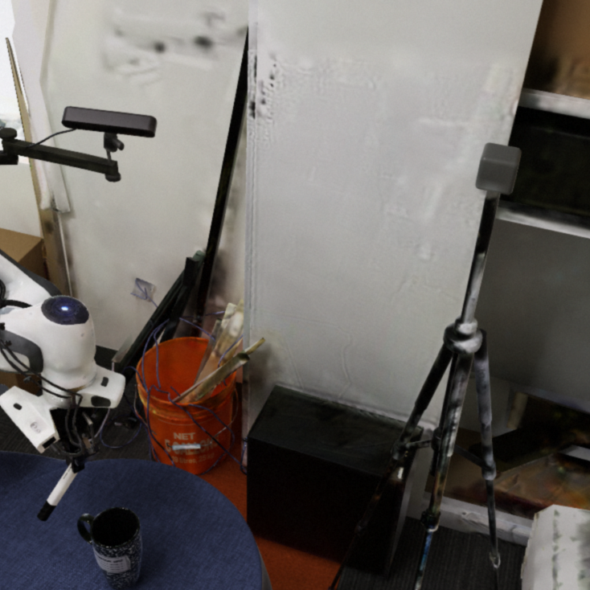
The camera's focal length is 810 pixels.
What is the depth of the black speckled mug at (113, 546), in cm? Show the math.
True span ~ 9.3 cm
Opposite edges: (95, 557), (140, 532)
Apparent span = sqrt((140 - 95)**2 + (557 - 532)**2) = 51 px
Distance = focal length * true span / apparent span = 810 * 9.3 / 51 = 147.7 cm
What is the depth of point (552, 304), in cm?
273.5
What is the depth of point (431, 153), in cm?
179.0
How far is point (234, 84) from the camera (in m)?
2.16
